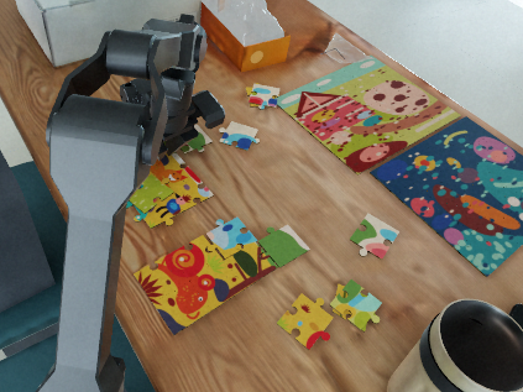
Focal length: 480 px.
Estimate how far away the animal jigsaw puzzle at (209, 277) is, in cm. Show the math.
Physical span ≈ 9.0 cm
Opposite edges: (191, 249), (225, 301)
Span in the image = sqrt((225 - 191)^2 + (301 - 249)^2) = 62 px
Distance from the camera = focal length * physical span / span in the image = 480 * 9.0 / 62 = 69.7 cm
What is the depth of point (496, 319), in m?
0.47
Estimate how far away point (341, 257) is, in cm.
69.9
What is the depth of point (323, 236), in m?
0.72
